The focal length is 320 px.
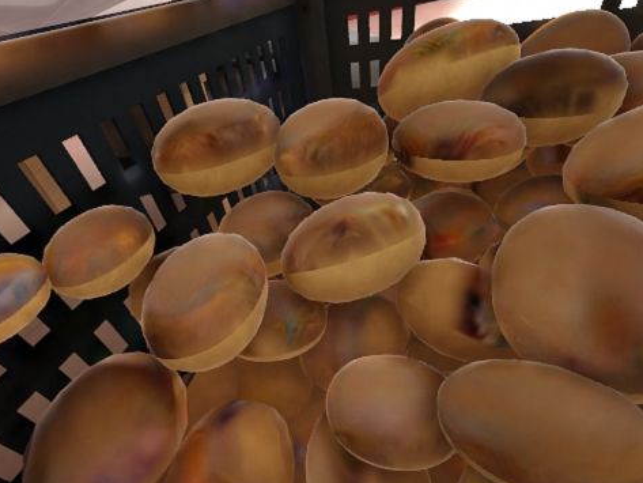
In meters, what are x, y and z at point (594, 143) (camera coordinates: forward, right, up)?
(0.123, 0.087, 0.032)

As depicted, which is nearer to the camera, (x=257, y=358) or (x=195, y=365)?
(x=195, y=365)

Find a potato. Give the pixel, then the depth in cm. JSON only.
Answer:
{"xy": [585, 290], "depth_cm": 8.7}

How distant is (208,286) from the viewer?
95 mm

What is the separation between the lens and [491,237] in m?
0.178

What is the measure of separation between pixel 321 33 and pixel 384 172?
0.532 feet

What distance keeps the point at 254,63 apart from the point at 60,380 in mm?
225

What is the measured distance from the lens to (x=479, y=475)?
88 millimetres

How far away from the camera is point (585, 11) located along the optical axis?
195 mm

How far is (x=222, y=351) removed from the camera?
95 millimetres

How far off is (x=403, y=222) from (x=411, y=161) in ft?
0.148

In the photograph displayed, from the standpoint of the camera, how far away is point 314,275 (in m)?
0.117

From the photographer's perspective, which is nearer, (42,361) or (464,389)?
(464,389)

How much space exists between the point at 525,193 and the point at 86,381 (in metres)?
0.196

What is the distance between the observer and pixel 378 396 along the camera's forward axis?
0.300ft

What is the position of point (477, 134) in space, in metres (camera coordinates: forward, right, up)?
(0.141, 0.059, 0.042)

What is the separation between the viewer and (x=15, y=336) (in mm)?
101

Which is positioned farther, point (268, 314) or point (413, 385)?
point (268, 314)
